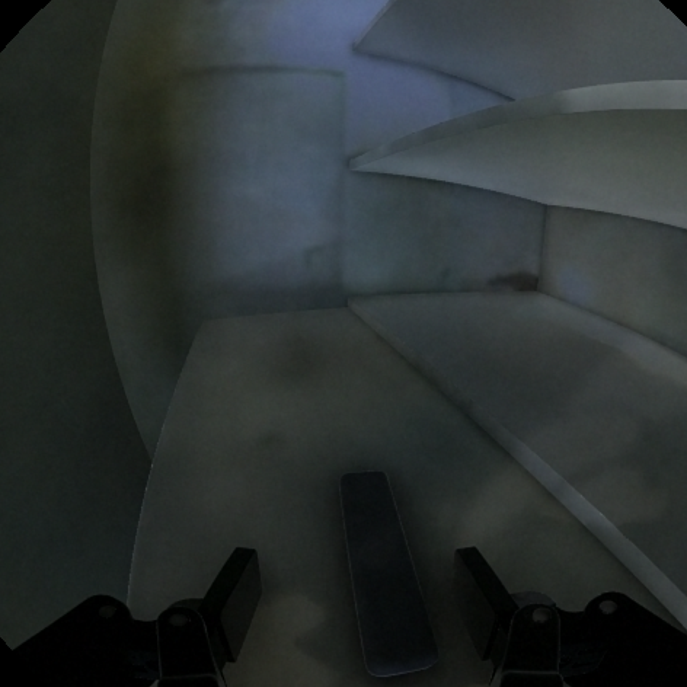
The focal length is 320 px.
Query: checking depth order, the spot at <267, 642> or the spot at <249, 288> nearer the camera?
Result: the spot at <267, 642>
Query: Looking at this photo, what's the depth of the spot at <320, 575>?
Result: 0.104 meters
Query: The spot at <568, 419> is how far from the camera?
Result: 0.171 meters
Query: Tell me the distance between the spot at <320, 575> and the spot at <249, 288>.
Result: 0.357 meters
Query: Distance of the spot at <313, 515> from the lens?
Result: 0.133 meters
